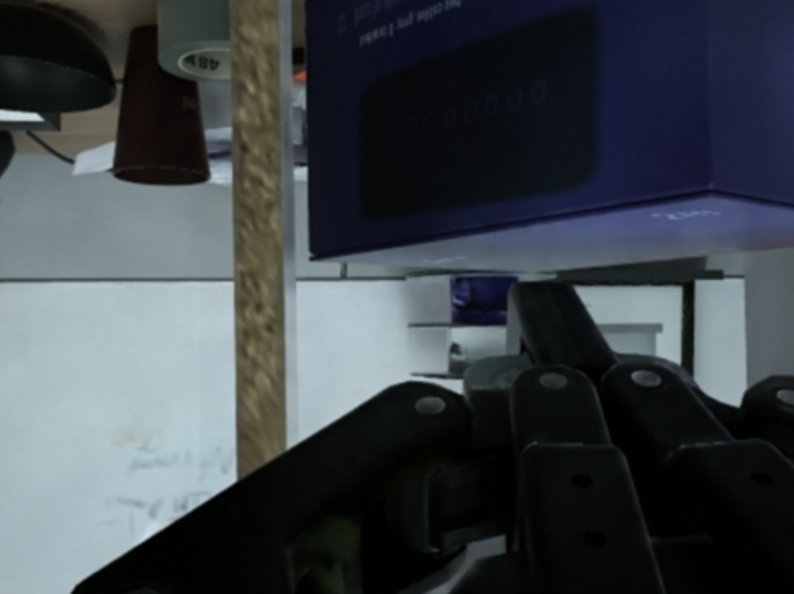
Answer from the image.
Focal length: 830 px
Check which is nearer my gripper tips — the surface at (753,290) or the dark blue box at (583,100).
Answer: the dark blue box at (583,100)
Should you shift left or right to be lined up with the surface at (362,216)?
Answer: left
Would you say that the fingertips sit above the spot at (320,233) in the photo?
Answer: no
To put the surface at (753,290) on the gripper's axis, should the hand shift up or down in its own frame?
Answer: down
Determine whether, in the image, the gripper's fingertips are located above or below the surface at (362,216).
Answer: below
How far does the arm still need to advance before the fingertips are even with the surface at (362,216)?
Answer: 5.7 inches
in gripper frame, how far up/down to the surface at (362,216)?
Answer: 1.0 inches down
